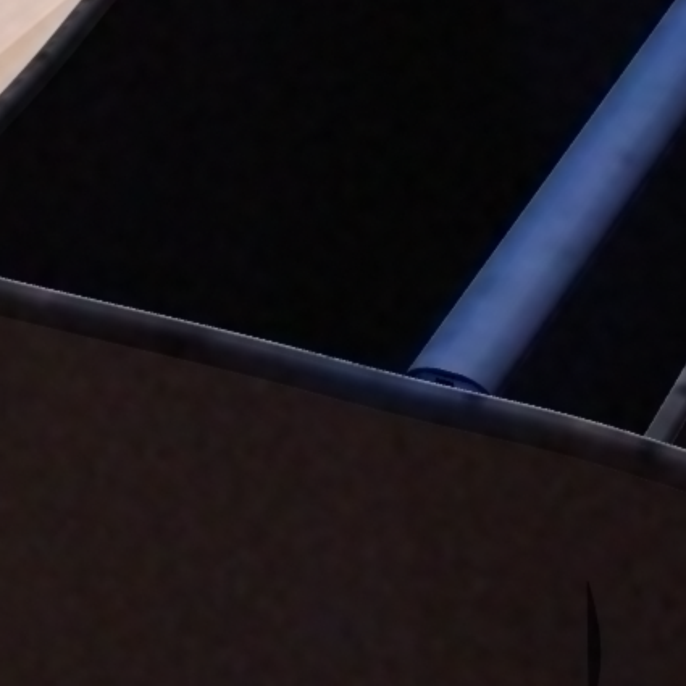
Prompt: distance camera point (384, 220)
Measure in cm.
Response: Estimated at 127.3 cm.

Prompt: Need depth of point (433, 430) from the camera. Measure in cm.
Response: 89.4 cm, roughly.

Prompt: Give me the range from the camera to point (604, 112). Measure in cm.
Response: About 106.2 cm from the camera.

Prompt: I need to know if point (491, 71) is closer than 90 cm to the camera. Answer yes or no.
Response: no

Prompt: Depth of point (94, 360) from the viewer? Measure in cm.
Response: About 93.4 cm from the camera.

Prompt: What's the z-distance of point (573, 352) from the camera? Measure in cm.
Response: It's roughly 102.6 cm from the lens.

